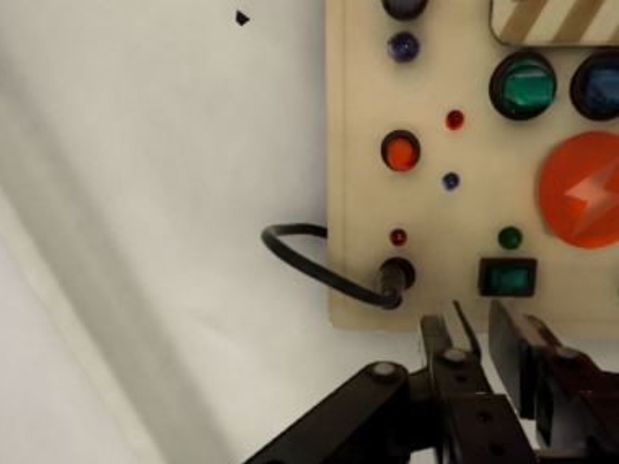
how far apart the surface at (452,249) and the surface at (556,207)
41 millimeters
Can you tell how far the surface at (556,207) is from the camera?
166 millimeters
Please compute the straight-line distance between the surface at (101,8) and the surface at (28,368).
185 millimeters
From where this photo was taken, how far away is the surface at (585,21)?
144 millimeters
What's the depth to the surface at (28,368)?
265 millimeters
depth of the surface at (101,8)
205 millimeters
